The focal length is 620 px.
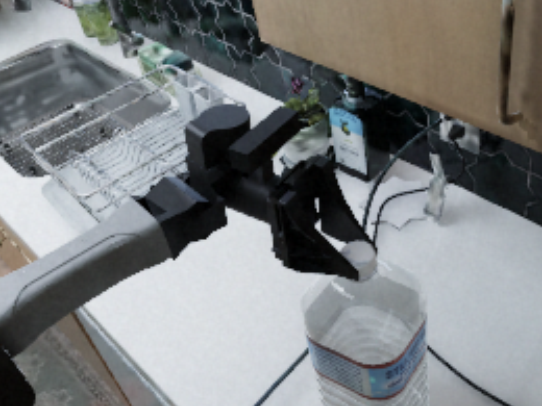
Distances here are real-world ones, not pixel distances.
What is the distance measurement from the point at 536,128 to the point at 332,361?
1.165 feet

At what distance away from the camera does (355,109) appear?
1.142 metres

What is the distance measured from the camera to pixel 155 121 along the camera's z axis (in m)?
1.549

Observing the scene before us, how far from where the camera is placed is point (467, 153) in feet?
3.629

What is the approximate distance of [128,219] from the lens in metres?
0.673

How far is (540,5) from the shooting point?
1.585 feet

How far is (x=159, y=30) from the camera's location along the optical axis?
1.824 m

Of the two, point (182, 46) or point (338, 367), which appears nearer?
point (338, 367)

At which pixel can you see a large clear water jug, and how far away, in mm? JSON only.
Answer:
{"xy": [380, 350], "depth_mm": 672}

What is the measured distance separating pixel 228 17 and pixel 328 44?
0.821m

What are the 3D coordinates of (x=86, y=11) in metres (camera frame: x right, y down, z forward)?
(-0.531, -0.558, 1.858)

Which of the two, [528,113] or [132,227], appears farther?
[132,227]

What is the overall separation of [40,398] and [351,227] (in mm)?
1823

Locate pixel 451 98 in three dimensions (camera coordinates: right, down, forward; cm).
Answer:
(18.5, -10.7, 62.1)

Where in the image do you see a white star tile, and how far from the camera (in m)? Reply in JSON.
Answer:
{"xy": [399, 215], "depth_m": 1.139}

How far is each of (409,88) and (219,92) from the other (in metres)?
0.731

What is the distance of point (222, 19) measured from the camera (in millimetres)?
1520

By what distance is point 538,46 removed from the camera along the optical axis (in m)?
0.506

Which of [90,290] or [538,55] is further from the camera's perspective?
[90,290]
